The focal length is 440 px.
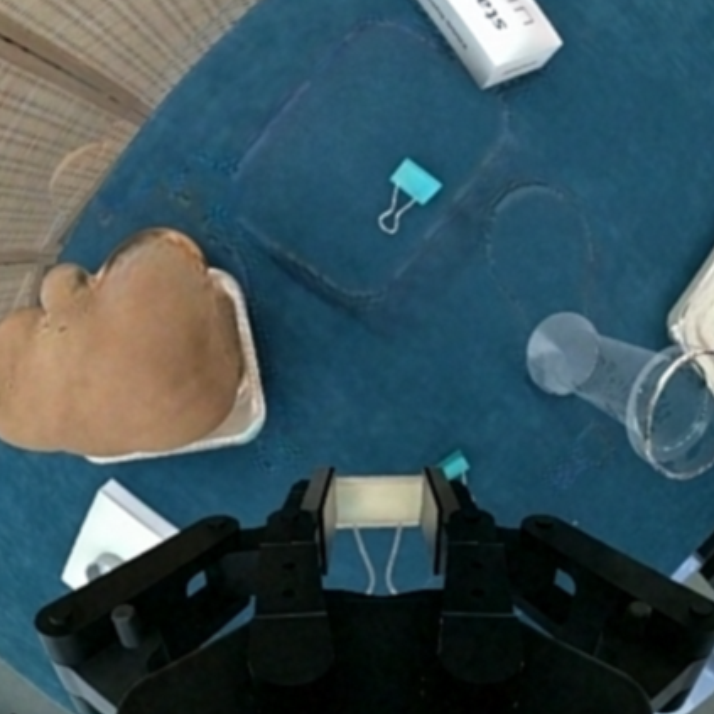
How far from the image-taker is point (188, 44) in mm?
674

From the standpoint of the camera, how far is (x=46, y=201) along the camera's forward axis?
32.75 inches

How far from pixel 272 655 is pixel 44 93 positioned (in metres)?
0.918

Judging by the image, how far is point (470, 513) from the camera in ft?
0.344

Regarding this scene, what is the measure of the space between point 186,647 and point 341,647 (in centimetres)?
4.5

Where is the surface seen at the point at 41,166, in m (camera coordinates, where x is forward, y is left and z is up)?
(0.719, 0.679, 0.412)

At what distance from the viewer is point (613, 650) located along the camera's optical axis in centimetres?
5.9

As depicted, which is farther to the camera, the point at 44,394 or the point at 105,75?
the point at 105,75

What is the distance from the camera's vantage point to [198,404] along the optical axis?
257 mm

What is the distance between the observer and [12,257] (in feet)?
2.848

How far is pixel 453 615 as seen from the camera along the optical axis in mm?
59

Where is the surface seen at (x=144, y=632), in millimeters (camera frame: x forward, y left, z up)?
(69, 43, -53)

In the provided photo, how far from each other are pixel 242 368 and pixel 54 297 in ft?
0.499

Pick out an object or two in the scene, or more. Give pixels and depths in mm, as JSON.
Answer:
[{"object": "small white carton", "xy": [490, 41], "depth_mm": 237}, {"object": "tall transparent container", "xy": [667, 389], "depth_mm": 214}, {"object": "cream binder clip", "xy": [382, 498], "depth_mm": 150}]

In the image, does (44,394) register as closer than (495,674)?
No

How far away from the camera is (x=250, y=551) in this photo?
9.9 cm

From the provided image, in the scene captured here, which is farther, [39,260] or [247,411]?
[39,260]

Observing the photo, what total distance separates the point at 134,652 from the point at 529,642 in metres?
0.072
